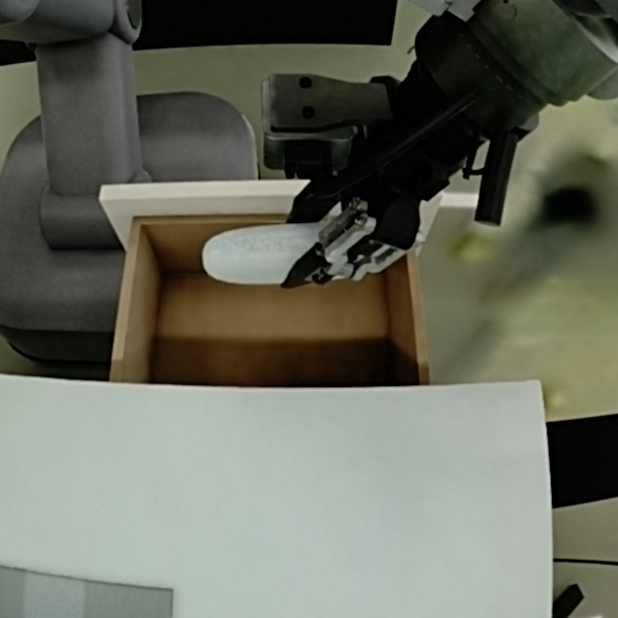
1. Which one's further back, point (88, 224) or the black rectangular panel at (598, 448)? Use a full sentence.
Of point (88, 224) and the black rectangular panel at (598, 448), the camera is farther from point (88, 224).
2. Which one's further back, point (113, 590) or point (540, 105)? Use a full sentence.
Of point (113, 590) and point (540, 105), the camera is farther from point (113, 590).
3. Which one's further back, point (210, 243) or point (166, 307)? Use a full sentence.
Of point (210, 243) and point (166, 307), the camera is farther from point (166, 307).
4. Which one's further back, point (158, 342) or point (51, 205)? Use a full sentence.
Of point (158, 342) and point (51, 205), the camera is farther from point (51, 205).
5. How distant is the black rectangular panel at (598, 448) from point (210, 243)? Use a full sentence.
A straight line from point (210, 243) to the black rectangular panel at (598, 448) would be 59.9 cm long.
